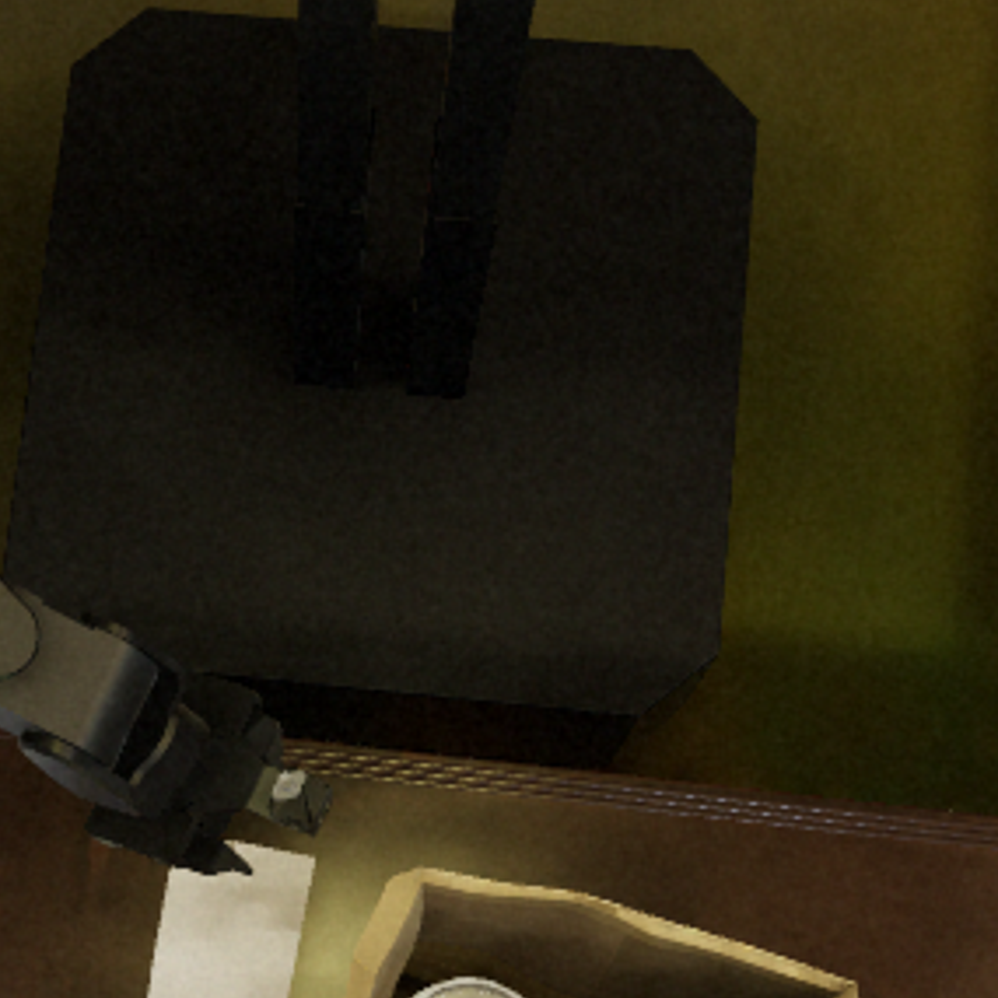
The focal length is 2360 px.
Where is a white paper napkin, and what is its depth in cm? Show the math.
Location: (197, 971)
Endpoints: (151, 966), (286, 992)
Size in the image = √((286 − 151)² + (992 − 966)²) = 137 px
Actual size ≈ 8.1 cm
Distance from the camera = focal length × actual size ÷ size in the image = 2360 × 8.1 ÷ 137 = 139.5 cm
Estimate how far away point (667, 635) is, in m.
1.962
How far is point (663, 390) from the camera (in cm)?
200.6
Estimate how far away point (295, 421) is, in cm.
202.0
